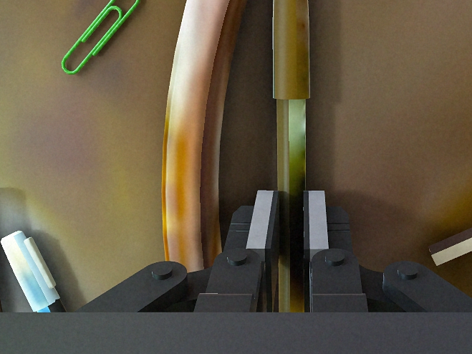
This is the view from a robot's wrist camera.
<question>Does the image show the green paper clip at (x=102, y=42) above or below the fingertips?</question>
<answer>The green paper clip at (x=102, y=42) appears above the fingertips in the image.</answer>
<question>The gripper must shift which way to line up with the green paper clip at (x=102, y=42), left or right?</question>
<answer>I'm going with left.</answer>
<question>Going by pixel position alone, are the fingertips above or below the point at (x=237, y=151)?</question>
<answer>The fingertips appear below the point at (x=237, y=151) in the picture.</answer>
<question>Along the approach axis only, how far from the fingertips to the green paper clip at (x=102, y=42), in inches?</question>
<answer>Estimated 2.1 inches.</answer>
